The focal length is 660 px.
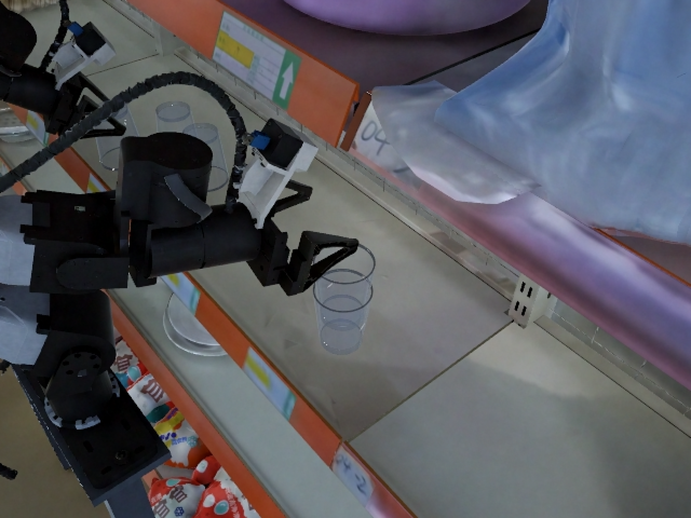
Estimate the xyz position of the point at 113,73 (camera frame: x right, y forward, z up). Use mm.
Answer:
(-439, 1251, 351)

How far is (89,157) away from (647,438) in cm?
88.4

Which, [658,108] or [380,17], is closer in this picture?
[658,108]

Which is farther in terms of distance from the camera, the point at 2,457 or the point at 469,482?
the point at 2,457

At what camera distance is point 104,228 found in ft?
1.831

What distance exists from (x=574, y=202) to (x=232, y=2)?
1.105 ft

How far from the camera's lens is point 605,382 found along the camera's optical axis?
762 millimetres

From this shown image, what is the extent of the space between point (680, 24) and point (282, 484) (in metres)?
0.958

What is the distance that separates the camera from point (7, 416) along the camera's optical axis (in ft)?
5.859

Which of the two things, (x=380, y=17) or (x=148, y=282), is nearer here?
(x=380, y=17)

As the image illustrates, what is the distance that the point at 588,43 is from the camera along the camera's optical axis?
0.297m

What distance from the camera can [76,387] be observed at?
623 millimetres

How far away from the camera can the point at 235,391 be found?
1191mm

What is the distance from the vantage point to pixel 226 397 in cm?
118.0

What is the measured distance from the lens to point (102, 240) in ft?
1.780

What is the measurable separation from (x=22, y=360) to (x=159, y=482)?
3.334 feet

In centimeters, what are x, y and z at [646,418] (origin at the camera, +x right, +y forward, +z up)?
(33.2, 72.9, -17.6)
